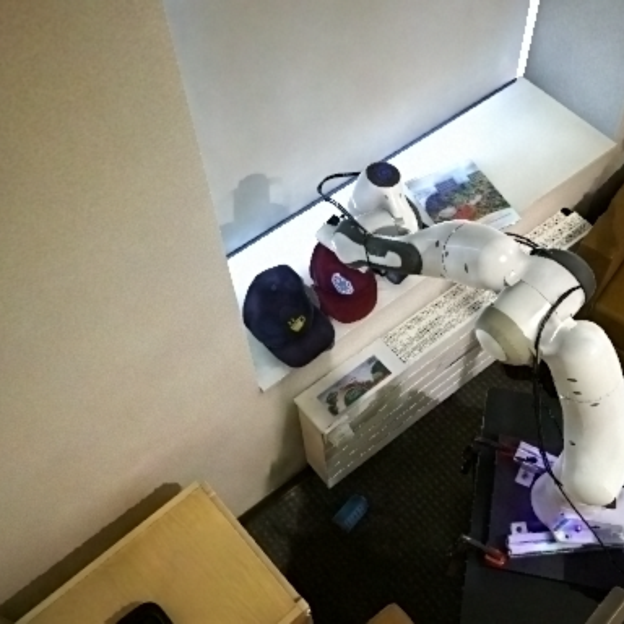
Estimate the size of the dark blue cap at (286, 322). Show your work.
Actual size ≈ 26.4 cm
Opposite edges: (255, 276), (312, 360)
Apparent size = √((312 - 255)² + (360 - 276)²) = 102 px
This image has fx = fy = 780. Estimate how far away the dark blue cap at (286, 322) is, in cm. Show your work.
Distance = focal length × actual size / apparent size = 780 × 26.4 / 102 = 201.9 cm
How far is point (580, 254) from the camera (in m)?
2.290
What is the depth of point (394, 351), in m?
2.159
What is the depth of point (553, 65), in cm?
236.5
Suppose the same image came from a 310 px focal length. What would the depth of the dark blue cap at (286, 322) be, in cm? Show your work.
Distance = focal length × actual size / apparent size = 310 × 26.4 / 102 = 80.2 cm
